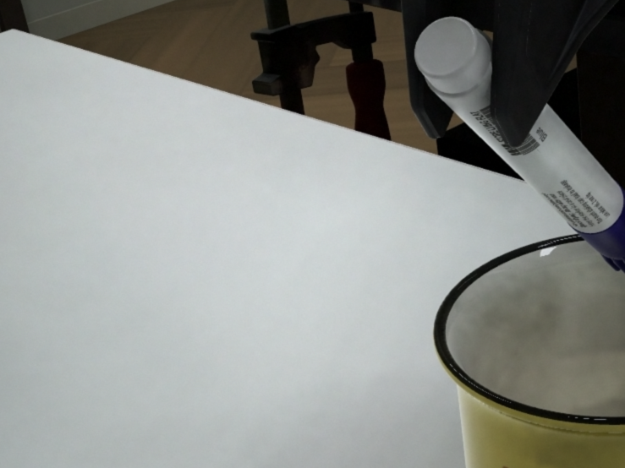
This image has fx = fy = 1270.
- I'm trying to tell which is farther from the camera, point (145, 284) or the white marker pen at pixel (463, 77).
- Point (145, 284).
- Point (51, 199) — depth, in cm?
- 69.0 cm.
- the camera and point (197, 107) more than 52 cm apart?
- Yes.
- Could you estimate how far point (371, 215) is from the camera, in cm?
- 61.2 cm.
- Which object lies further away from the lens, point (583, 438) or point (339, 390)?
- Point (339, 390).
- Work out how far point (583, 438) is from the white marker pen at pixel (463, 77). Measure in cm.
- 11.0 cm.
